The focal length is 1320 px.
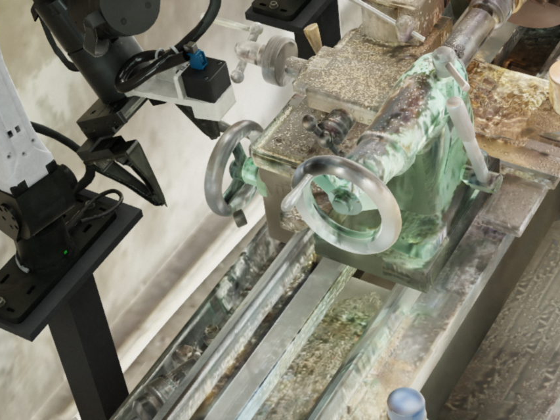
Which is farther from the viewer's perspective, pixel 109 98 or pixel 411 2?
pixel 411 2

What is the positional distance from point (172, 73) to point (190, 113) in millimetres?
116

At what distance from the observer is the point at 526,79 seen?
59.69 inches

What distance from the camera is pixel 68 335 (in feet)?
5.404

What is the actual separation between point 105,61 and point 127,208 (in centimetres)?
50.3

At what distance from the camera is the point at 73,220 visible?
1.592m

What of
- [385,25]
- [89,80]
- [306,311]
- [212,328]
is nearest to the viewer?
[89,80]

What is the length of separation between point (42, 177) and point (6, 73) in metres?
0.129

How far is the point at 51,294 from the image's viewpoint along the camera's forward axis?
60.66 inches

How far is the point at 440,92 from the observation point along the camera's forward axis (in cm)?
137.2

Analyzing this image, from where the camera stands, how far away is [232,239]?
2.838 metres

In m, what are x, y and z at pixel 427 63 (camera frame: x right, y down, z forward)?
(0.155, -0.154, 1.391)

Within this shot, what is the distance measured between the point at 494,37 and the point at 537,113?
0.796 feet

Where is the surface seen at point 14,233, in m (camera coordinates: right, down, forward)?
(-0.300, 0.026, 1.489)

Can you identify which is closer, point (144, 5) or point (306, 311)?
point (144, 5)

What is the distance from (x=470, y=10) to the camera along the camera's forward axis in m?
1.476

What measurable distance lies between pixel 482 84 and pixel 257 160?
0.272 meters

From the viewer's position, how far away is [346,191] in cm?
128.7

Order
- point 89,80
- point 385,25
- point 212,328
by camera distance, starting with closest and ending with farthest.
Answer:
point 89,80 < point 385,25 < point 212,328

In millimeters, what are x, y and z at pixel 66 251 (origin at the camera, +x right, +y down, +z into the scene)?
(-250, 49, 1550)

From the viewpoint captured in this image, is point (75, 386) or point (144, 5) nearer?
point (144, 5)

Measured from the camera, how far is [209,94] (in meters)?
1.110

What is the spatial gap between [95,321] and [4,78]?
0.390 metres
